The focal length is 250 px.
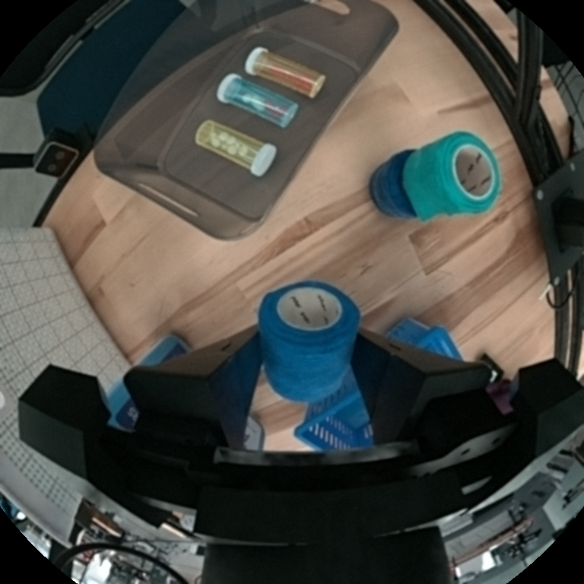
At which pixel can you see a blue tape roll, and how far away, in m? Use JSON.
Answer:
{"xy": [319, 361], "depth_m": 0.098}

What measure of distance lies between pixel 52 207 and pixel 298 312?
0.334 metres

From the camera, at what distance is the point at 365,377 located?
99mm

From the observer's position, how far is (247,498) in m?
0.032

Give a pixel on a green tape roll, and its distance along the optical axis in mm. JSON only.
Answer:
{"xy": [463, 159], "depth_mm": 106}

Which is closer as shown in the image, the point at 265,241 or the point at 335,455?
the point at 335,455

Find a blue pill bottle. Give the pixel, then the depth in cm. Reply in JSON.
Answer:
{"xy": [250, 93], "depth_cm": 14.9}

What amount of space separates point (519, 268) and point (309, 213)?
25.5 centimetres

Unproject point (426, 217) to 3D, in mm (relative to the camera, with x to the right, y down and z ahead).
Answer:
(83, -46, 135)

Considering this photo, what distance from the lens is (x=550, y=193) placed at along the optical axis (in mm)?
153

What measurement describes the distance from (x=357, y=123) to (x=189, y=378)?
0.725ft

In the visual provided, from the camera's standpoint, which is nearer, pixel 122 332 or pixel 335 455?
pixel 335 455

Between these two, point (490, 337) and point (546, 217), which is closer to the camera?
point (546, 217)

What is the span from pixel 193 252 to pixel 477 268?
281mm

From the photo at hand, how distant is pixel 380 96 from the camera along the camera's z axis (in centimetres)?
16.7

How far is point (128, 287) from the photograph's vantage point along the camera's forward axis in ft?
0.738

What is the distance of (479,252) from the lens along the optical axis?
0.203 metres

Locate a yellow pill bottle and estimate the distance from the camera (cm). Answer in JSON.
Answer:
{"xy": [219, 134], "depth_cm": 16.0}

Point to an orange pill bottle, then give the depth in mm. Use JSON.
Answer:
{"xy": [293, 77], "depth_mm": 146}

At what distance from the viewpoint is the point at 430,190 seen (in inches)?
4.33

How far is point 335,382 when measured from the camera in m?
0.118

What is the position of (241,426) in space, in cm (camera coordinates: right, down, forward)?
(-1.9, 5.1, 8.4)
